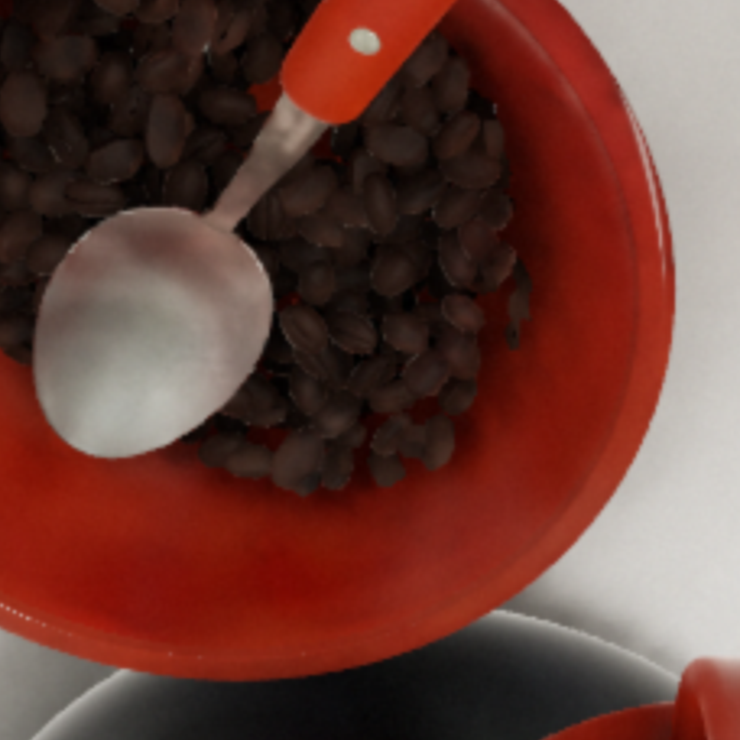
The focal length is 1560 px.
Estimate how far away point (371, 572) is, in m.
0.321
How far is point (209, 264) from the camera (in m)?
0.301
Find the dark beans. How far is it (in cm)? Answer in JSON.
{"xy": [456, 355], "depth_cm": 31.0}
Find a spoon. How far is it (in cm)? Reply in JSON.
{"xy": [199, 332], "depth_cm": 31.2}
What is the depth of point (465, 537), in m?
0.313
